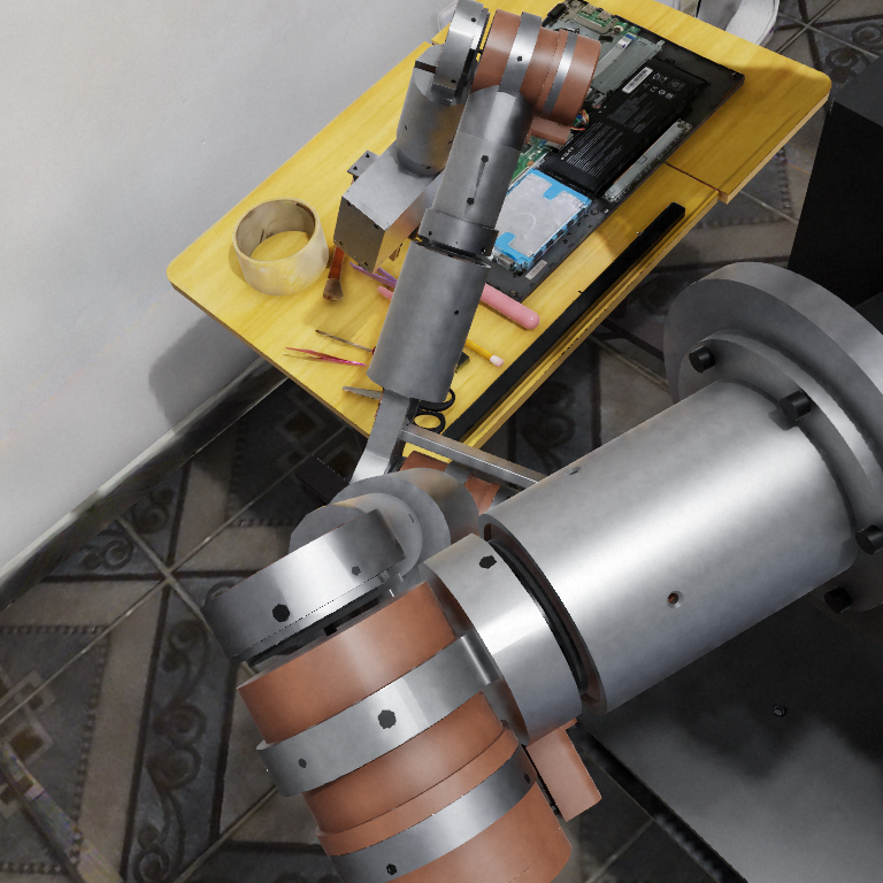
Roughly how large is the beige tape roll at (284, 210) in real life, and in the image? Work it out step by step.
Physical span ≈ 10.0 cm
Edge pixels: (265, 200), (296, 291)
Span in the image = √((296 − 265)² + (291 − 200)²) = 96 px
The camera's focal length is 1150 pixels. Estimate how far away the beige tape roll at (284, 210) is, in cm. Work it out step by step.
Depth = focal length × physical span ÷ span in the image = 1150 × 10.0 ÷ 96 = 119.8 cm
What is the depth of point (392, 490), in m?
0.614
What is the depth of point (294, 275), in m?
1.146
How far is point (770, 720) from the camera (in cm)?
105.1
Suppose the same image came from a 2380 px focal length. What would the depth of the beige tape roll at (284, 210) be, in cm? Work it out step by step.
Depth = focal length × physical span ÷ span in the image = 2380 × 10.0 ÷ 96 = 247.9 cm
